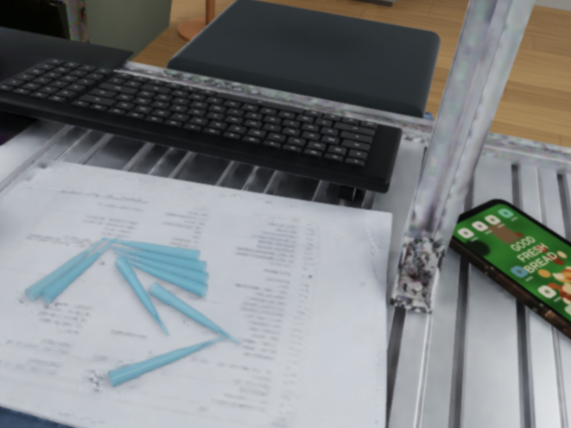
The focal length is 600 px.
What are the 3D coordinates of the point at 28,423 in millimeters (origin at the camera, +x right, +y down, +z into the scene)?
(-136, 111, 315)

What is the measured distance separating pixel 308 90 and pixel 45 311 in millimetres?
939

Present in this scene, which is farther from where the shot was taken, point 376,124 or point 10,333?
point 376,124

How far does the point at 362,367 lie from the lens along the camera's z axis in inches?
14.21

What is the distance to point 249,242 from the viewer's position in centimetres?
44.1

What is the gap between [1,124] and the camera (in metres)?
0.535

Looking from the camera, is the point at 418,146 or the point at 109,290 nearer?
the point at 109,290

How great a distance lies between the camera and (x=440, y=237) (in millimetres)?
401

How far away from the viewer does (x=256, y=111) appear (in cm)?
55.1

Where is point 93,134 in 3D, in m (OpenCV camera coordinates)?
(-0.174, -0.072, 0.544)

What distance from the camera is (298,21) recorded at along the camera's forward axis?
151.2cm

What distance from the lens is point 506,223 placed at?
1.548 feet

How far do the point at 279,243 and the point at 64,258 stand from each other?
0.151m

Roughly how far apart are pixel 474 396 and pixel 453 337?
0.044 meters

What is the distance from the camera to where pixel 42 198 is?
460mm

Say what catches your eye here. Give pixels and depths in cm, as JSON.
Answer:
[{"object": "black keyboard", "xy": [33, 90], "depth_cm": 53.6}]

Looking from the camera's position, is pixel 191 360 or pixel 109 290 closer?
pixel 191 360

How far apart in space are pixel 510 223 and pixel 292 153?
179mm
